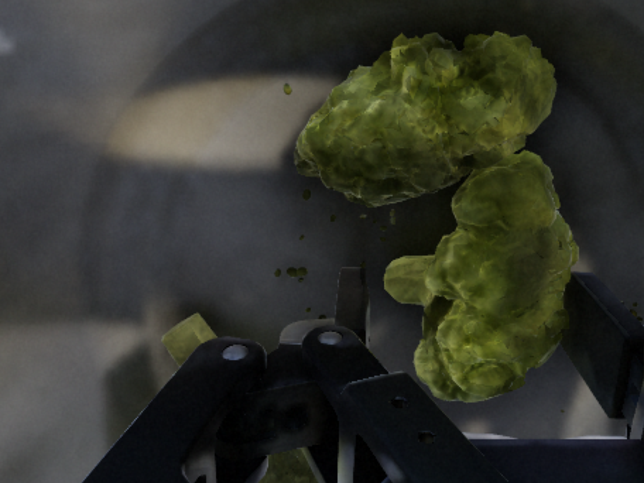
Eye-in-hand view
**Question:** Not the pixel distance, the real one: how far is the broccoli floret located at (490,85) from the food located at (499,322)?
**Answer:** about 5.7 cm

**Question:** Has the broccoli floret located at (490,85) got more than 20 cm of space between it and the camera?
**Answer:** nope

**Question:** Tell me: the spot at pixel (243,136) or the spot at pixel (617,321), which is nearer the camera?
**Answer:** the spot at pixel (617,321)

**Question:** Next: the spot at pixel (528,312) or the spot at pixel (629,240), which is closer to the camera?
**Answer:** the spot at pixel (528,312)

**Question:** Distance of the food located at (499,322) from camera < 7.8 cm?
**Answer:** nope

